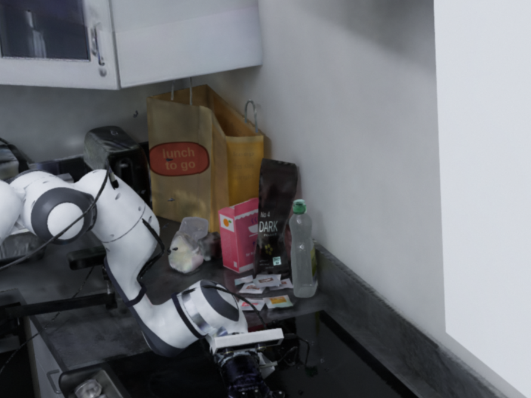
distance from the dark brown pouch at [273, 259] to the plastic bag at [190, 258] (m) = 0.2
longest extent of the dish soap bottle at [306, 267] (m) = 0.2
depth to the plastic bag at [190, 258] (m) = 3.6
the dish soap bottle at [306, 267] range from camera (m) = 3.4
